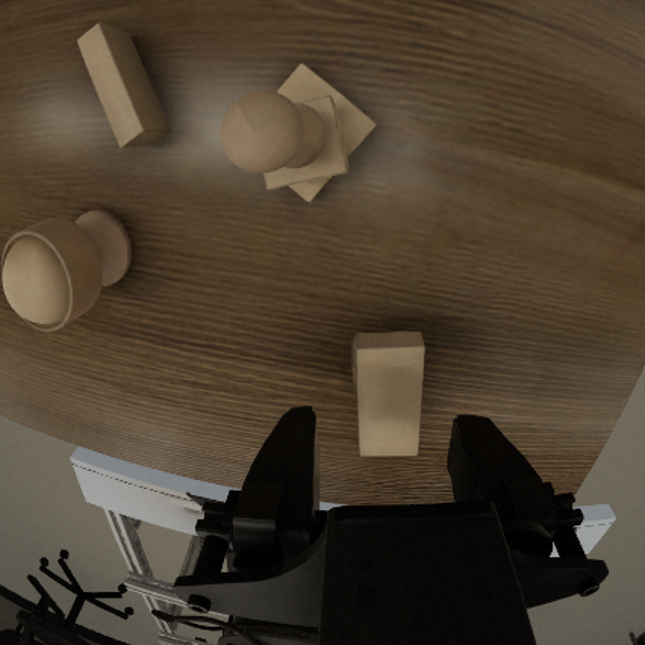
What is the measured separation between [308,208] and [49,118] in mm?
158

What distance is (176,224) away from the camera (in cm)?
19.3

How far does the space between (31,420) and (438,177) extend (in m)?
0.34

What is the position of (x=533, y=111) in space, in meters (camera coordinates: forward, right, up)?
(0.155, 0.097, 0.098)

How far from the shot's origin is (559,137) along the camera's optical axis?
158 mm

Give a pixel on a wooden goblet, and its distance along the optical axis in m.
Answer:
(84, 243), 0.158 m

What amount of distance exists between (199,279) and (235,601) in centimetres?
15.9

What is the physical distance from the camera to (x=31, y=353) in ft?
0.78

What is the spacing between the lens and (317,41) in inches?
5.97

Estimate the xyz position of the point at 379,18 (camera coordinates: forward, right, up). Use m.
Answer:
(0.145, 0.022, 0.134)

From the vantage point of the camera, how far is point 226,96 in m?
0.17

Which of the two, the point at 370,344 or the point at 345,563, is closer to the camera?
the point at 345,563

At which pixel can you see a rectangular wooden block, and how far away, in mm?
(394,389), 171 mm

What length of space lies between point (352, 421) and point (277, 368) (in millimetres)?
54

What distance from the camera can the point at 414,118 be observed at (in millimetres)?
163

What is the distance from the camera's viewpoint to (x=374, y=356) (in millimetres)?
165

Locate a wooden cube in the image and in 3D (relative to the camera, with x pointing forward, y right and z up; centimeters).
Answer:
(335,158), at (13.8, 0.4, 5.9)

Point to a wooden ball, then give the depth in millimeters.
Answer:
[29, 292], 139 millimeters

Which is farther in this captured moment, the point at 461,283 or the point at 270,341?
the point at 270,341

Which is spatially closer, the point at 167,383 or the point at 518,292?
the point at 518,292

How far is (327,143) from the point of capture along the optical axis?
0.14 m
